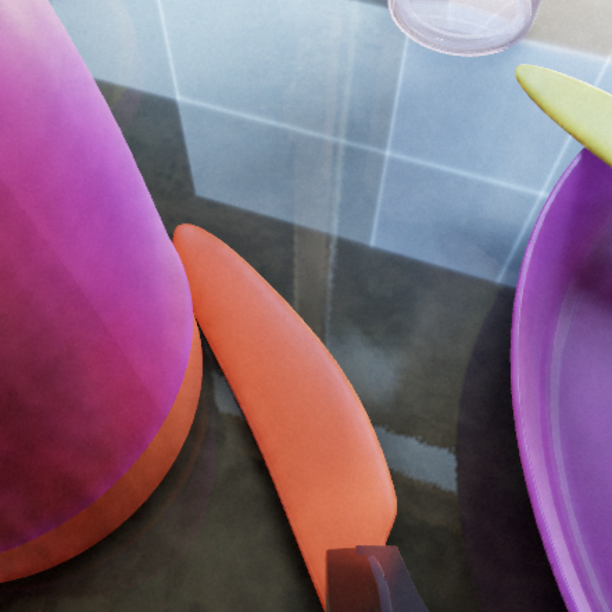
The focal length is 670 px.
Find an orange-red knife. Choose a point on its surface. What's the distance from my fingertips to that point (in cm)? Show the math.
Where the fingertips would meet: pixel (361, 610), depth ≈ 10.6 cm
Orange-red knife: pixel (256, 325), depth ≈ 13.9 cm
Ahead = object depth - fingertip depth = 13.9 - 10.6 = 3.3 cm
Right of the fingertips ≈ -1.9 cm
Down from the fingertips ≈ -4.2 cm
Total distance = √(ahead² + right² + down²) = √(3.3² + (-1.9)² + (-4.2)²) = 5.7 cm
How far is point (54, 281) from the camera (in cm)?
7.4
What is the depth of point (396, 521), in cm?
12.2
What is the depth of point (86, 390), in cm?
8.8
